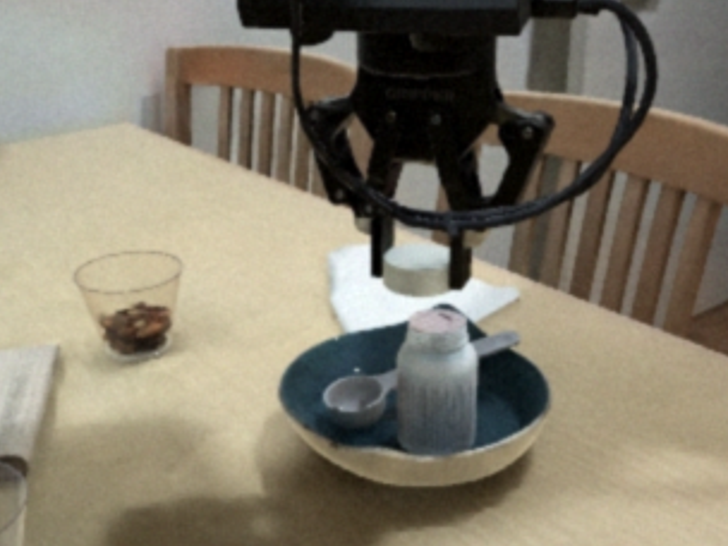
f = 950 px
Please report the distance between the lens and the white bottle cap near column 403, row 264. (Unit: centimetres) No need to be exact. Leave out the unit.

55

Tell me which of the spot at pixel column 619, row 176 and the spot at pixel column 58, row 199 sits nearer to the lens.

spot at pixel column 58, row 199

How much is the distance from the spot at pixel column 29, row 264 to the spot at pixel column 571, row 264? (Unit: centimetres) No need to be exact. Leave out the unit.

147

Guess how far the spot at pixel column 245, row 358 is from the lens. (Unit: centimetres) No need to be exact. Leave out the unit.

76

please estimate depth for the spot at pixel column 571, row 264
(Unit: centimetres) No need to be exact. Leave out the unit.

219

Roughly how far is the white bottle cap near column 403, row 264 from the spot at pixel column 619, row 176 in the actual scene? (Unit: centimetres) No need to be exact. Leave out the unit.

176

